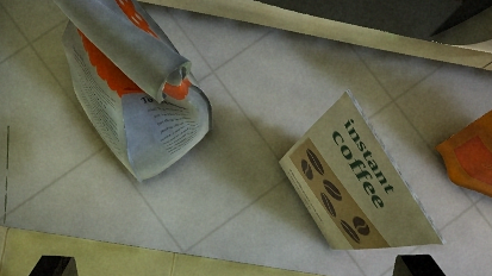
- Compared with the jaws, is the instant coffee box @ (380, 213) on the left or the right?
= right
- Fingertips: closer than 20 cm to the silver bag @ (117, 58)?
= yes
- State the distance between the gripper fingertips and point (321, 74). Use centimetres. Just the number.
= 29.6
- How much do the fingers need to go left or right to get in line with point (116, 211) in centimetres? Just the number. Positive means right.
= -9.1
